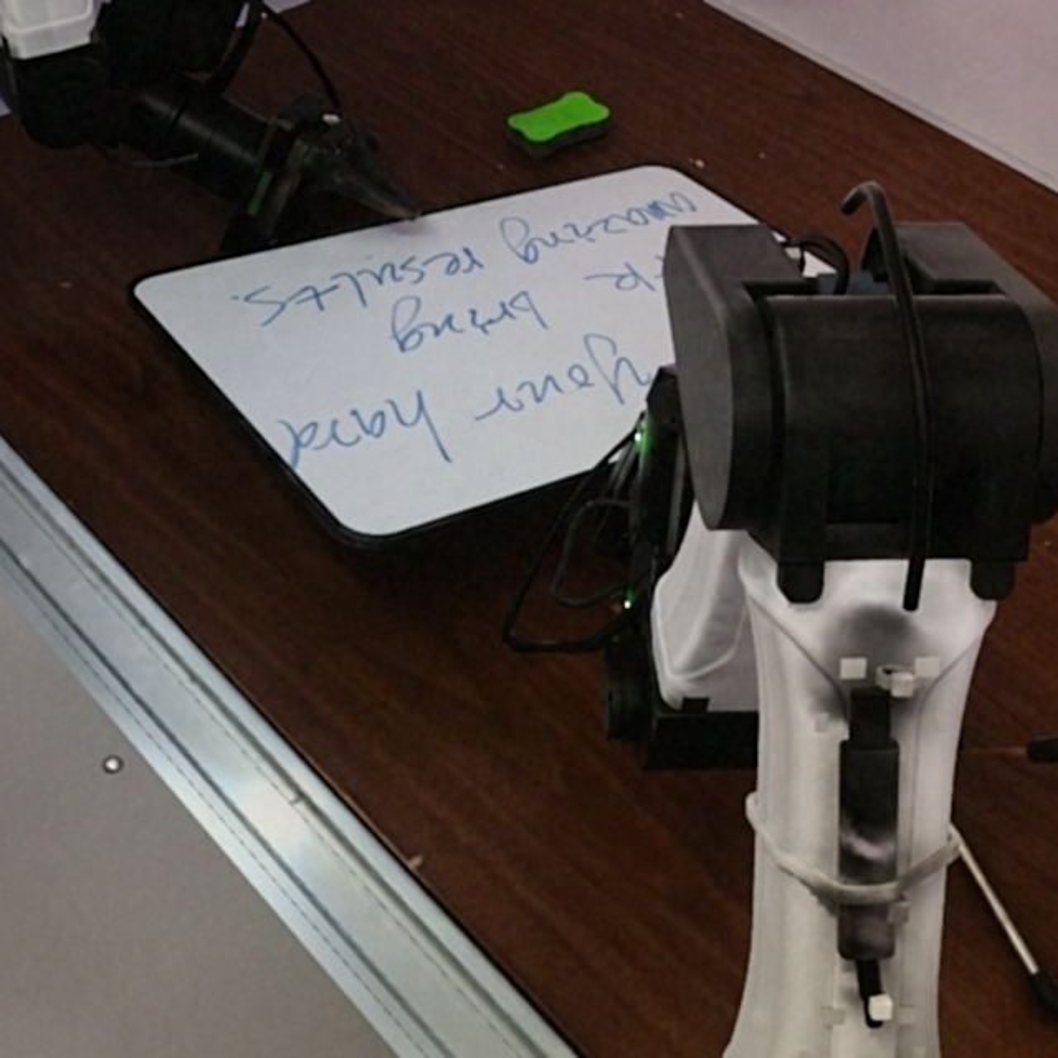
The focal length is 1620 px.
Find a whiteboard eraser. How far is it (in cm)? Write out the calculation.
Pixel: (551, 134)
Endpoints: (510, 146), (606, 109)
Span in the image = sqrt((606 - 510)**2 + (146 - 109)**2) = 103 px
Actual span ~ 7.6 cm
Distance from the camera = focal length * actual span / span in the image = 1620 * 7.6 / 103 = 119.5 cm
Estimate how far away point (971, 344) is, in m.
0.416
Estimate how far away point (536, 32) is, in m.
1.281
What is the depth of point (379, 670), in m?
0.825
